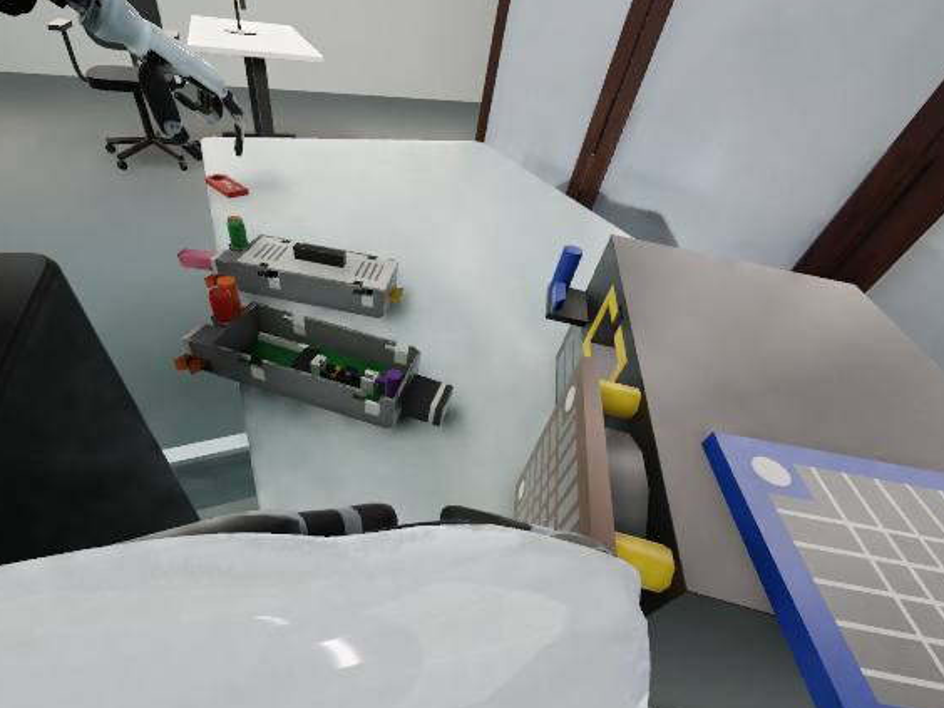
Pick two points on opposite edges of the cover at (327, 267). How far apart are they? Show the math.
True size ≈ 15.1 cm
Edge pixels: (245, 252), (389, 279)
Apparent size = √((389 - 245)² + (279 - 252)²) = 147 px
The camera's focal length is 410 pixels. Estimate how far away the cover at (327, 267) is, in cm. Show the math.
Depth = focal length · true size / apparent size = 410 · 15.1 / 147 = 42.1 cm
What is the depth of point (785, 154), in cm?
50.2
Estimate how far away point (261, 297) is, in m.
0.425
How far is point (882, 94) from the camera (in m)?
0.416
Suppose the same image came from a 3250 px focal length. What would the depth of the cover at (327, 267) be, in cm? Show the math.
Depth = focal length · true size / apparent size = 3250 · 15.1 / 147 = 333.8 cm
